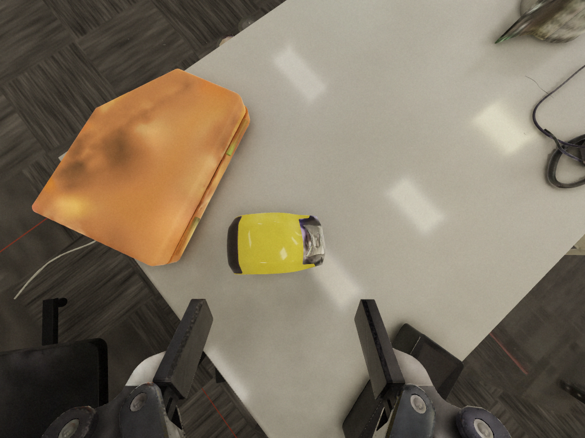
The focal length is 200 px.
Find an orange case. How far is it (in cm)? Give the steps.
Pixel: (110, 169)
Endpoints: (100, 242), (188, 72)
Size in pixels = sqrt((188 - 100)^2 + (242 - 72)^2) = 191 px
Actual size: about 18.4 cm
Distance from the camera = focal length * actual size / size in pixels = 200 * 18.4 / 191 = 19.3 cm
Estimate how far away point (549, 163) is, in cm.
23.4
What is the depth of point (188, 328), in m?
0.094
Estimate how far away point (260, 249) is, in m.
0.137
